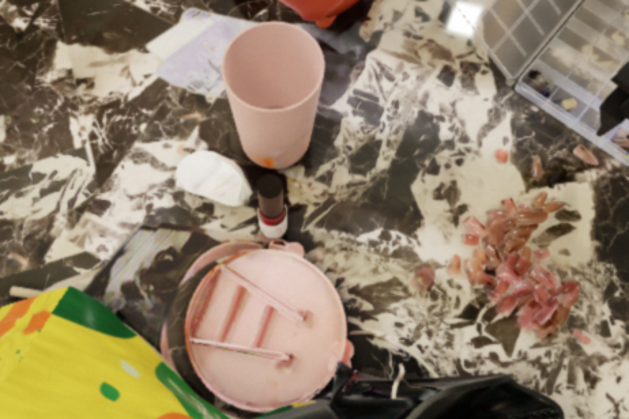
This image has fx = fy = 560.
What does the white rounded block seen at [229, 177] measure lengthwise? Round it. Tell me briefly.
Maybe 7 cm.
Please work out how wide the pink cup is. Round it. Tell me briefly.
Approximately 8 cm.
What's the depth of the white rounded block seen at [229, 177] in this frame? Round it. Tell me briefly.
Estimated at 51 cm.
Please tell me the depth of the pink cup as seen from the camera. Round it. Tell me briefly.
The depth is 49 cm.
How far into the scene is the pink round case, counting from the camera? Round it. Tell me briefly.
Around 47 cm.
